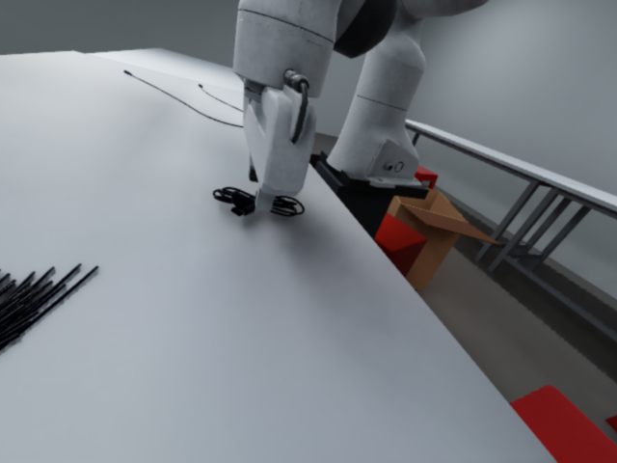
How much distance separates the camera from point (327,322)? ~21.4 centimeters
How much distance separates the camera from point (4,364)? ~13.7 centimeters
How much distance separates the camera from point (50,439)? ~11.8 centimeters
